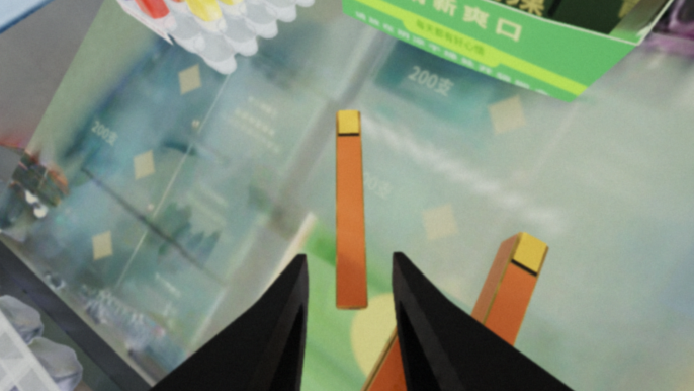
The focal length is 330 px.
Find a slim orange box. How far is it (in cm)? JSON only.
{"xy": [353, 190], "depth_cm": 13.4}
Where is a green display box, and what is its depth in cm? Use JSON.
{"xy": [551, 51], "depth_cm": 15.2}
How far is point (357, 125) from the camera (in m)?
0.15
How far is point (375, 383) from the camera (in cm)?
11.0
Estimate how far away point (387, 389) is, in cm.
10.9
